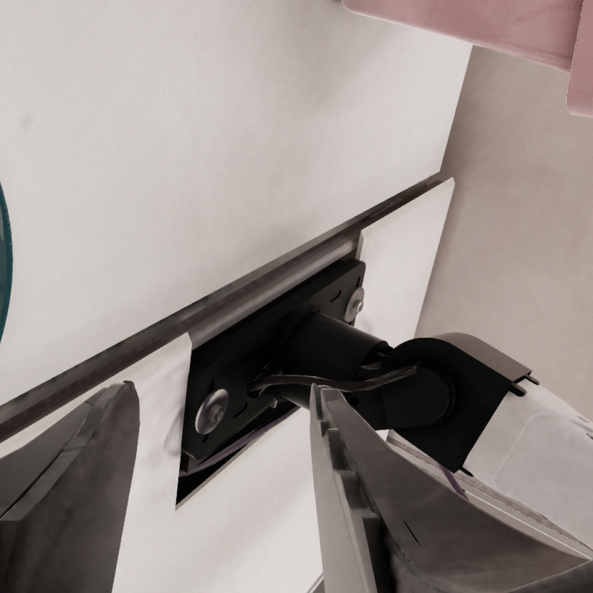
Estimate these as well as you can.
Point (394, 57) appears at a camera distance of 0.474 m.
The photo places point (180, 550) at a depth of 0.483 m.
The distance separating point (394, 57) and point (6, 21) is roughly 0.308 m.
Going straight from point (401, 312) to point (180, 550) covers 0.328 m.
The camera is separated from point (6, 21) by 0.220 m.
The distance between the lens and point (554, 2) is 0.310 m.
